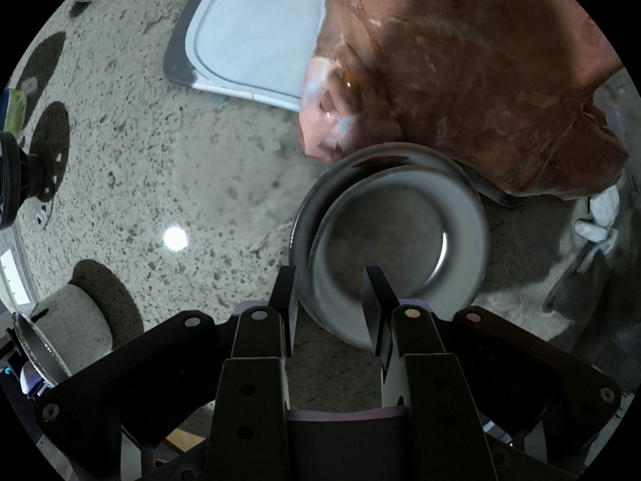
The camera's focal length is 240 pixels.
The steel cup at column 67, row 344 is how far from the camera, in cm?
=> around 11.0 cm
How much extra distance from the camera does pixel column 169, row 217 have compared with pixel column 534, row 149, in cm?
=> around 5.0 cm
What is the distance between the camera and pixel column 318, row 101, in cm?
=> around 11.4 cm
